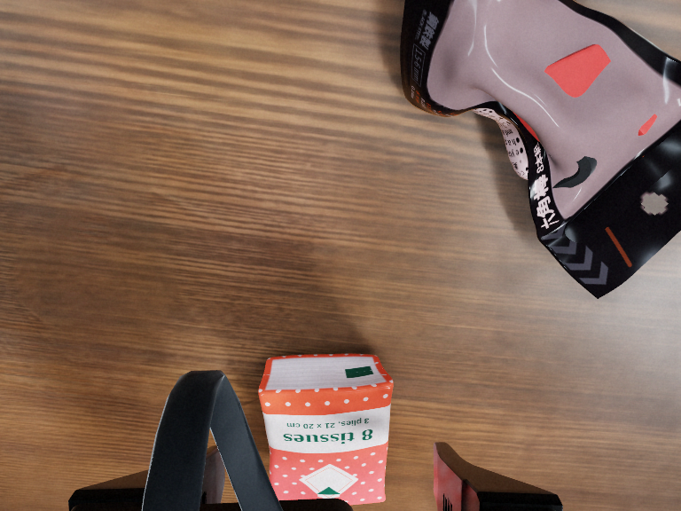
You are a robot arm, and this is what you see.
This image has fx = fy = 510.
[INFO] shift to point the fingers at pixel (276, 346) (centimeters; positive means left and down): [2.4, -4.0]
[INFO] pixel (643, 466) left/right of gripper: right
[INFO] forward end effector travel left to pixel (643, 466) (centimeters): 6.2
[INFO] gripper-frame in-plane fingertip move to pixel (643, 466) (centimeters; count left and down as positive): [-16.6, 3.4]
